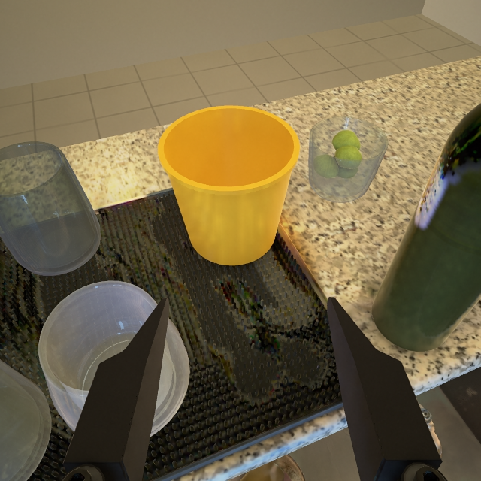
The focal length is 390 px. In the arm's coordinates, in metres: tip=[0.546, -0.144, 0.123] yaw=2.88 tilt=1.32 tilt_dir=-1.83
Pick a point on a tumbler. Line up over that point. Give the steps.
Tumbler: at (49, 222)
Where the gripper would land: (246, 448)
Gap right in the picture ≈ -0.167 m
Gap up in the picture ≈ 0.157 m
Picture right, in the arm's axes = (cos(yaw), sin(yaw)) = (cos(2.88), sin(2.88)) = (-0.966, 0.259)
Picture up, in the arm's axes = (-sin(yaw), cos(yaw)) = (-0.259, -0.966)
Move = gap right · picture right + gap up · picture up = -0.167 · (-0.966, 0.259) + 0.157 · (-0.259, -0.966) = (0.121, -0.195) m
New position = tip + move = (0.546, -0.144) + (0.121, -0.195) = (0.667, -0.339) m
Length of the move = √(0.121² + (-0.195)²) = 0.229 m
Lined up before the move (within 0.02 m)? 0.229 ≥ 0.02, so no
